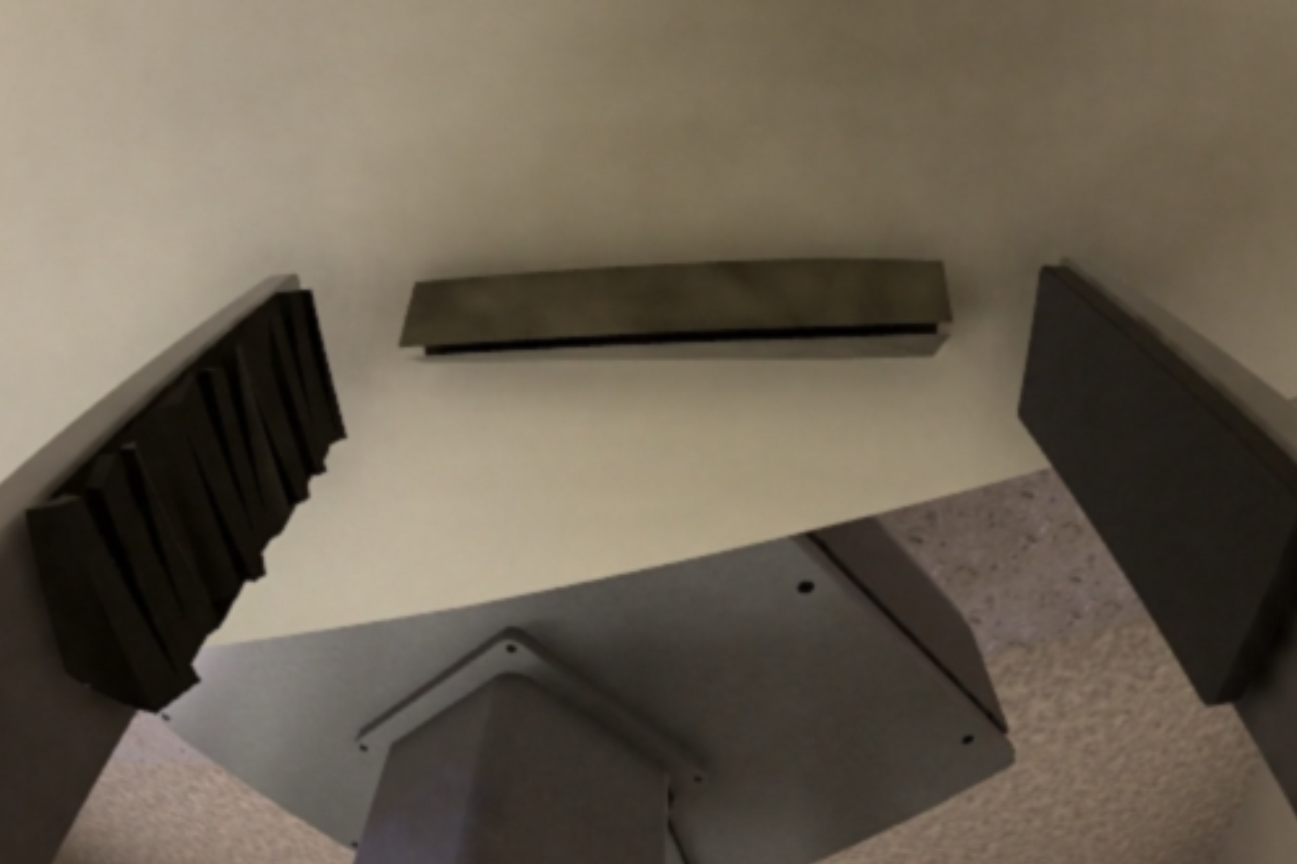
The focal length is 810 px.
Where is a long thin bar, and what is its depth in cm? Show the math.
Pixel: (658, 304)
Edges: (407, 312), (949, 308)
Apparent size = √((949 − 407)² + (312 − 308)²) = 542 px
True size ≈ 6.4 cm
Distance from the camera = focal length × true size ÷ apparent size = 810 × 6.4 ÷ 542 = 9.6 cm
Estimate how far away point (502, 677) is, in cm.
46.5
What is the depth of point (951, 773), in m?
0.547
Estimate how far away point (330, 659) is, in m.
0.483
